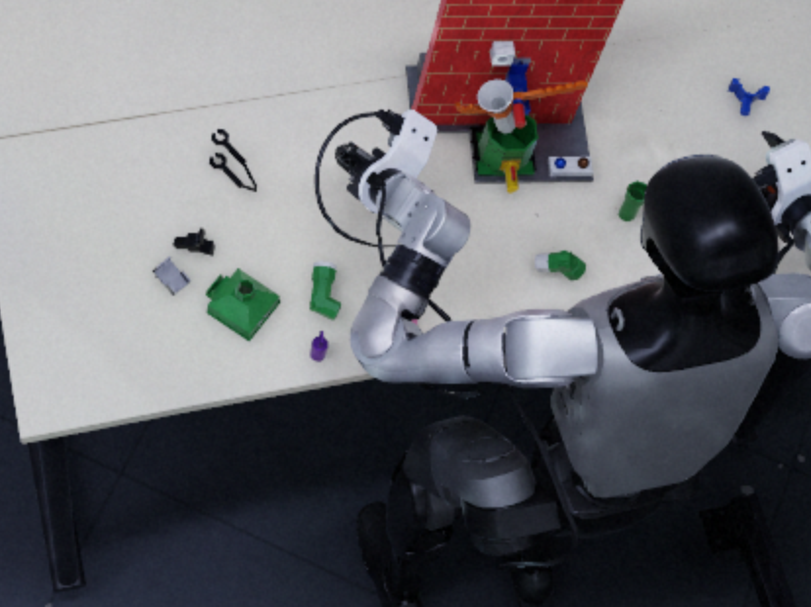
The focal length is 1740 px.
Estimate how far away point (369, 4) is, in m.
2.310
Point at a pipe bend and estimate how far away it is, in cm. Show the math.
Pixel: (324, 292)
Edges: (324, 317), (328, 262)
Size in pixels = √((328 - 324)² + (317 - 262)²) = 55 px
Physical size ≈ 6.7 cm
Depth = focal length · physical size / size in pixels = 1740 · 6.7 / 55 = 212.0 cm
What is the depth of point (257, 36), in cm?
227.0
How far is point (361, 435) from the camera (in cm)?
287.0
